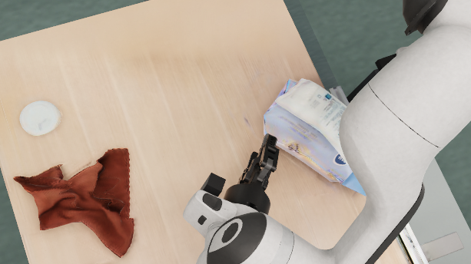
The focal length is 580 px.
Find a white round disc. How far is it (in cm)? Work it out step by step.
Location: (44, 116)
Edges: (22, 126), (57, 108)
Apparent size = sqrt((57 - 22)**2 + (126 - 108)**2) = 39 px
Real size ~ 8.0 cm
Depth = focal length * real size / apparent size = 580 * 8.0 / 39 = 119.0 cm
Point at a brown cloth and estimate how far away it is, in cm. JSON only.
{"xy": [81, 195], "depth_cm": 110.9}
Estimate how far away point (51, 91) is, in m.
1.198
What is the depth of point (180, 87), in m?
1.222
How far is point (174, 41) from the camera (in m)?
1.253
